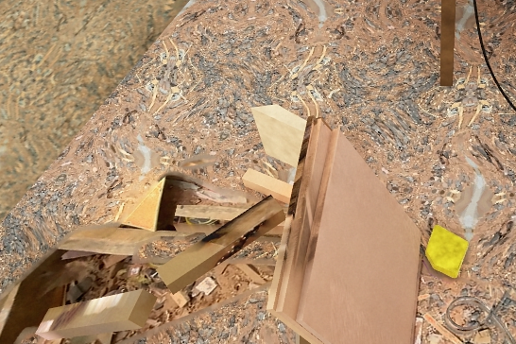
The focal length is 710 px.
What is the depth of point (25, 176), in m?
2.287
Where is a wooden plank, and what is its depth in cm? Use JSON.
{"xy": [254, 178], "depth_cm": 208.8}
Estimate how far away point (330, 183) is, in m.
1.565
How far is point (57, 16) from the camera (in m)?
2.685
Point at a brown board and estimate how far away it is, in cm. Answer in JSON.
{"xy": [291, 292], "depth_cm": 140.2}
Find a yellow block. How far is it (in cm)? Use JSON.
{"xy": [442, 247], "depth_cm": 191.1}
